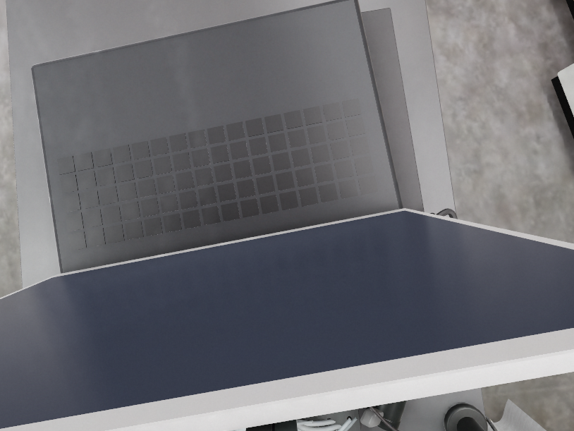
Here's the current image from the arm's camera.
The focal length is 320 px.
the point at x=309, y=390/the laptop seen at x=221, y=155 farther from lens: The laptop seen at x=221, y=155.
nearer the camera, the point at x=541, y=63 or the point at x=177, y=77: The point at x=177, y=77.
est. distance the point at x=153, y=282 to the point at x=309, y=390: 0.154 m.
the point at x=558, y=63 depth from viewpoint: 1.314 m.
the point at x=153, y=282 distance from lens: 0.199 m.
